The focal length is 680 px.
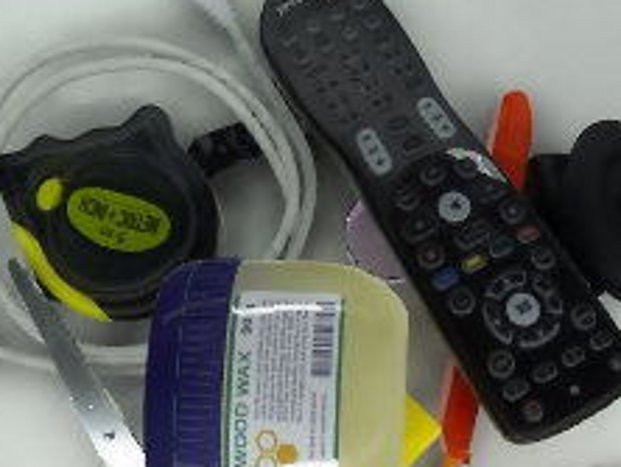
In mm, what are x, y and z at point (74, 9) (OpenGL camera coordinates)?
(-95, 88, -288)

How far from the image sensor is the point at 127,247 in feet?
0.769

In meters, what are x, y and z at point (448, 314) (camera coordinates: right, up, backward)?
(0.044, -0.027, -0.216)

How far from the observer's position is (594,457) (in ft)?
0.831

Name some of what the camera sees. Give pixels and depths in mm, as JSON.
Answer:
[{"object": "black scissors", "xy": [116, 432], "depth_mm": 235}, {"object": "black handset", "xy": [485, 272], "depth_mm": 219}, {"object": "rounded container", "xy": [309, 398], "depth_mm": 165}]

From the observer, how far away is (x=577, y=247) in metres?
0.230

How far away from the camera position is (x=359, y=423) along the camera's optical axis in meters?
0.163

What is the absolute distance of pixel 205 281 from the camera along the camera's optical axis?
18.3cm

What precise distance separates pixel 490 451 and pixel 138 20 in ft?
0.723

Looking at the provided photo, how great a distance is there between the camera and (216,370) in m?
0.172

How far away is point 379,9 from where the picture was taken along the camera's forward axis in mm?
264

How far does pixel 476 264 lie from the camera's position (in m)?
0.219
